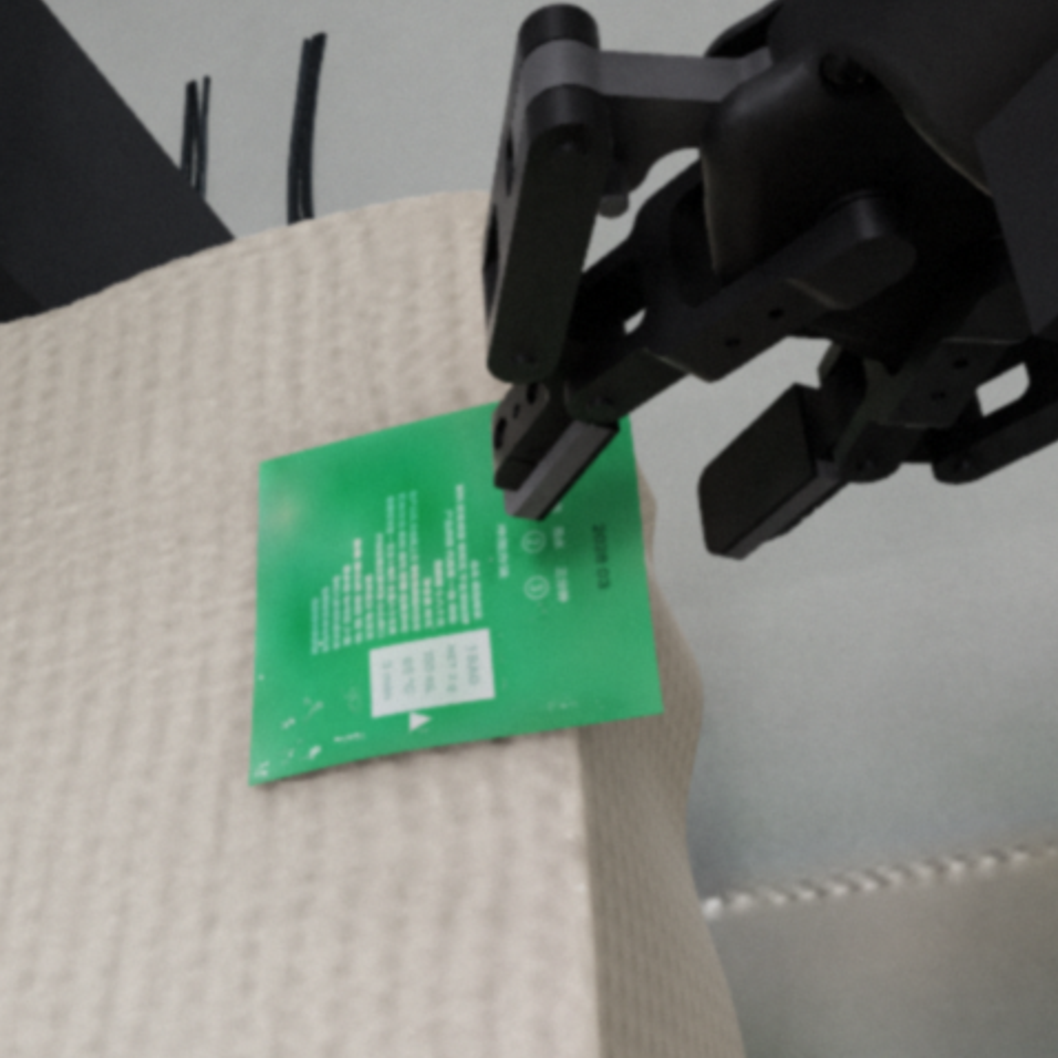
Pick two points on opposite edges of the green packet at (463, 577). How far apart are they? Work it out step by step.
Actual size ≈ 9.3 cm
Endpoints: (256, 613), (643, 546)
Apparent size = √((643 - 256)² + (613 - 546)²) = 393 px
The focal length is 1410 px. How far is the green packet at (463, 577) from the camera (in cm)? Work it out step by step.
Distance from the camera = focal length × actual size / apparent size = 1410 × 9.3 / 393 = 33.4 cm
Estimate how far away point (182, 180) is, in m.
0.697
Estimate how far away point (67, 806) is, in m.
0.331
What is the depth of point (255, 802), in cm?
31.2
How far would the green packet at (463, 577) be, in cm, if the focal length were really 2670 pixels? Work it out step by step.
Distance from the camera = focal length × actual size / apparent size = 2670 × 9.3 / 393 = 63.2 cm
